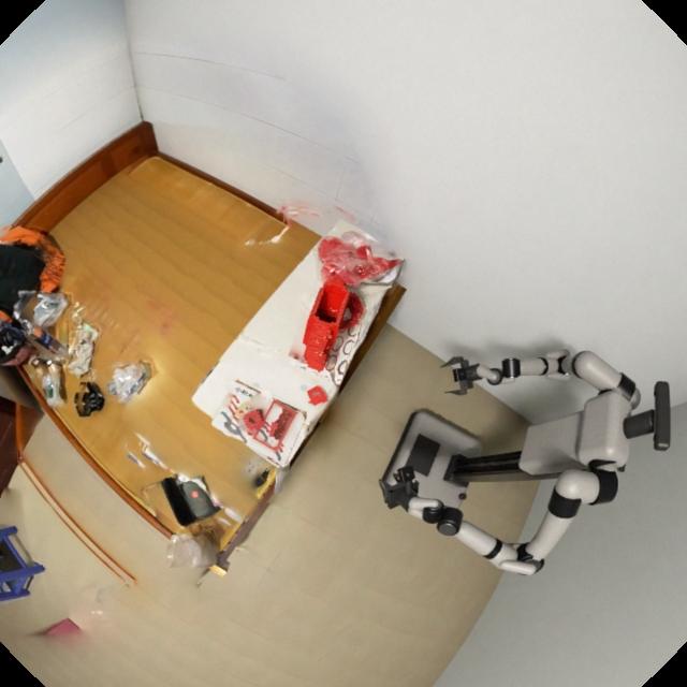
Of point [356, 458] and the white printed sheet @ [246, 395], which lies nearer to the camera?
the white printed sheet @ [246, 395]
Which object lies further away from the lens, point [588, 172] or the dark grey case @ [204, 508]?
the dark grey case @ [204, 508]
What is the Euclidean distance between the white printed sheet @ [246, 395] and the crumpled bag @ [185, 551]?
0.66 m
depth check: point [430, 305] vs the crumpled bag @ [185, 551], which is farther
point [430, 305]
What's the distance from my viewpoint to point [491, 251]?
1.20 m
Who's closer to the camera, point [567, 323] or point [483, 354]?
point [567, 323]
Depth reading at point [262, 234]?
1.64 m
